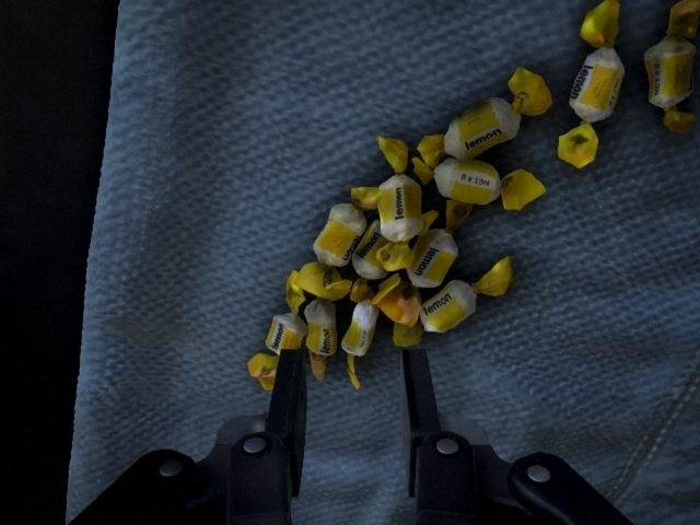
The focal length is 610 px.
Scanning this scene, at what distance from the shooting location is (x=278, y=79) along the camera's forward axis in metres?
0.227

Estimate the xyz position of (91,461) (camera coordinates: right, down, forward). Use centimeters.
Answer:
(-12.3, 9.5, 29.2)

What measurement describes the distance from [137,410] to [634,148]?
0.244m

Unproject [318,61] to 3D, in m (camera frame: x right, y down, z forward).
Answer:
(-0.011, -0.074, 0.224)

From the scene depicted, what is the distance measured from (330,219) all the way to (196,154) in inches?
2.27

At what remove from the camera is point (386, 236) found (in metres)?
0.237

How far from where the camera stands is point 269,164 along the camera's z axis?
9.53 inches

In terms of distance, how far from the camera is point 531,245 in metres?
0.256

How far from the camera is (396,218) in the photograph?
231 mm

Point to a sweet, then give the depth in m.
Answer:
(677, 66), 0.210 m

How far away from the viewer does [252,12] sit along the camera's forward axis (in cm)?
21.7

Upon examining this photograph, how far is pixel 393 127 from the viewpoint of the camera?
0.236 meters

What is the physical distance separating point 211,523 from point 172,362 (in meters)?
0.162

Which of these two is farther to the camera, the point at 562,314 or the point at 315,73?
the point at 562,314

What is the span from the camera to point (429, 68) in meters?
0.225

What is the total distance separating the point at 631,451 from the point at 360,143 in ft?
0.678

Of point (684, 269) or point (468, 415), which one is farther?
point (468, 415)

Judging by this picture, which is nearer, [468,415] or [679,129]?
[679,129]
